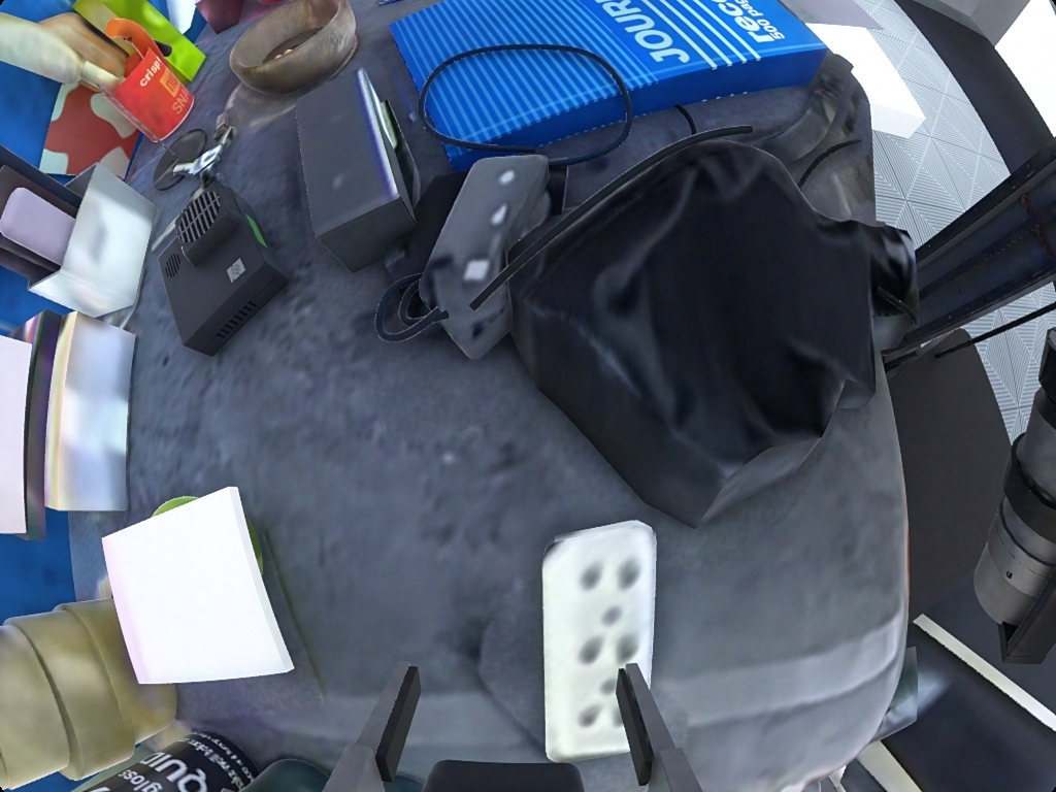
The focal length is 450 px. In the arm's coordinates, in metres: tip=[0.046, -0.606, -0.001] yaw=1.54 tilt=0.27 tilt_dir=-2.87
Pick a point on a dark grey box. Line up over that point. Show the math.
Dark grey box: at (372, 200)
Spot straight below the gripper: (531, 624)
Gap right in the image ≈ -0.073 m
Gap up in the image ≈ 0.202 m
Image right, in the arm's axes = (cos(yaw), sin(yaw)) = (cos(1.54), sin(1.54)) = (0.031, 1.000)
Image up, in the arm's axes = (-sin(yaw), cos(yaw)) = (-1.000, 0.031)
Move = gap right · image right + gap up · image up = -0.073 · (0.031, 1.000) + 0.202 · (-1.000, 0.031) = (-0.204, -0.067) m
New position = tip + move = (0.046, -0.606) + (-0.204, -0.067) = (-0.158, -0.673) m
Length of the move = √((-0.204)² + (-0.067)²) = 0.215 m
Lined up before moving (within 0.02 m)? 0.215 ≥ 0.02, so no
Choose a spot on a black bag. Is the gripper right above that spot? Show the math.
Black bag: at (705, 296)
Spot straight below the gripper: (531, 624)
Gap right in the image ≈ 0.073 m
Gap up in the image ≈ 0.141 m
Image right, in the arm's axes = (cos(yaw), sin(yaw)) = (cos(1.54), sin(1.54)) = (0.031, 1.000)
Image up, in the arm's axes = (-sin(yaw), cos(yaw)) = (-1.000, 0.031)
Move = gap right · image right + gap up · image up = 0.073 · (0.031, 1.000) + 0.141 · (-1.000, 0.031) = (-0.139, 0.077) m
New position = tip + move = (0.046, -0.606) + (-0.139, 0.077) = (-0.093, -0.529) m
Length of the move = √((-0.139)² + 0.077²) = 0.159 m
Lined up (within 0.02 m)? 0.159 ≥ 0.02, so no
